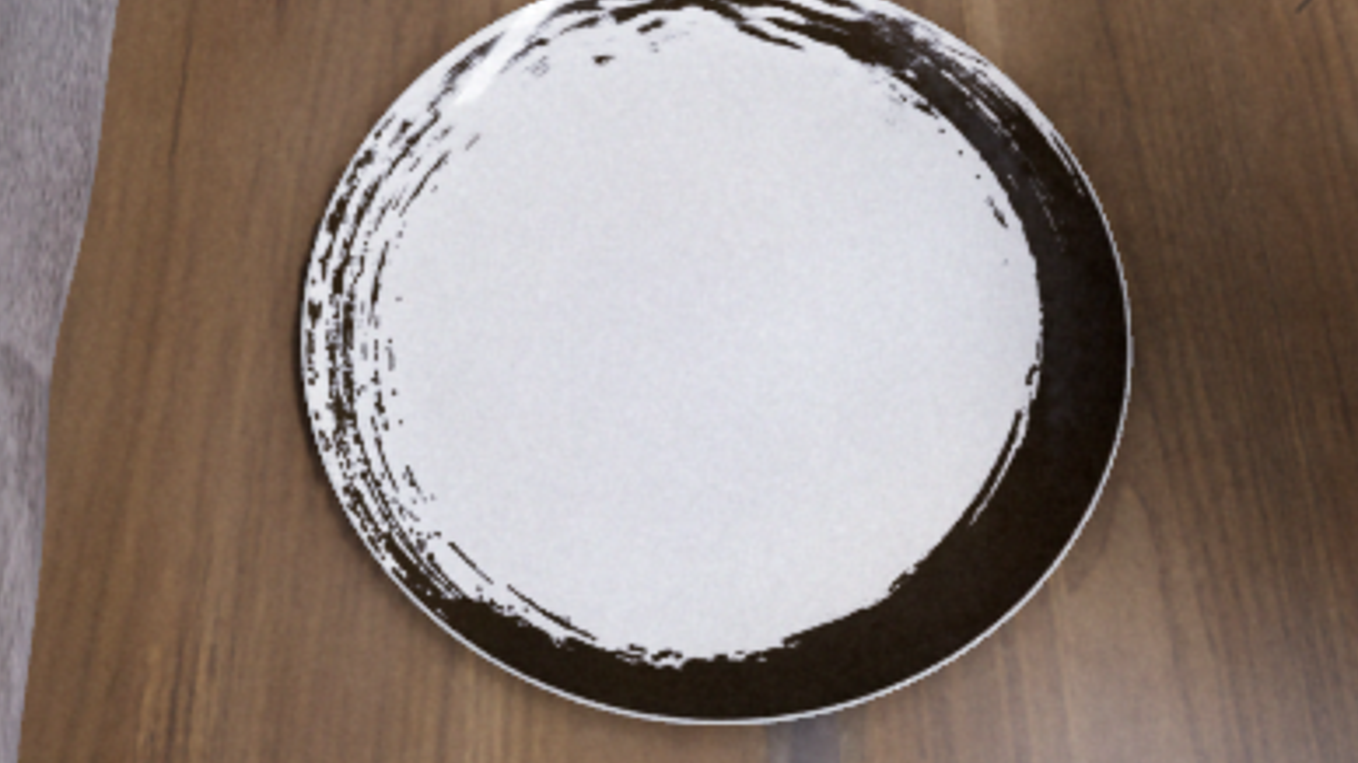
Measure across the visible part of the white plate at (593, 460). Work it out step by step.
True span ≈ 26.1 cm
Edges: (301, 344), (1130, 344)
Span in pixels = 1130 - 301 = 829 px
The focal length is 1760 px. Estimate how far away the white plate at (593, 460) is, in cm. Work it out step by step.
Depth = focal length * true span / span in pixels = 1760 * 26.1 / 829 = 55.4 cm
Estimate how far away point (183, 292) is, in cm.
58.9
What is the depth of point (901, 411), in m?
0.551
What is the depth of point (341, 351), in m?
0.562
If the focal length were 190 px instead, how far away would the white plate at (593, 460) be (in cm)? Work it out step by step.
Depth = focal length * true span / span in pixels = 190 * 26.1 / 829 = 6.0 cm
